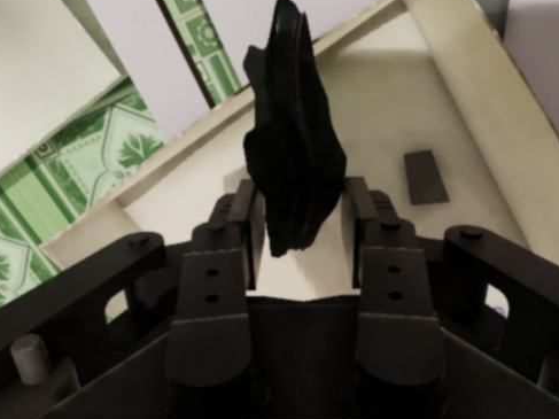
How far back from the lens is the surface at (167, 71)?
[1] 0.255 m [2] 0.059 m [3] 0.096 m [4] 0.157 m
1
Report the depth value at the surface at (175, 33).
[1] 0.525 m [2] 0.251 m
2
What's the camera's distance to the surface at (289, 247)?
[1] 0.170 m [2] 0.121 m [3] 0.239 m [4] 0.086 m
1
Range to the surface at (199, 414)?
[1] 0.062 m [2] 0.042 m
1
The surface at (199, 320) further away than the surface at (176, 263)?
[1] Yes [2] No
2
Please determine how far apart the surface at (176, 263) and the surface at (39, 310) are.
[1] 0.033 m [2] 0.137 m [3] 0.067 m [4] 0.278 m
1
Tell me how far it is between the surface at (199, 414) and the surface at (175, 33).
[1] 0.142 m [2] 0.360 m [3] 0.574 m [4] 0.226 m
4
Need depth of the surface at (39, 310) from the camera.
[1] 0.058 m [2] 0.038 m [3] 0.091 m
3
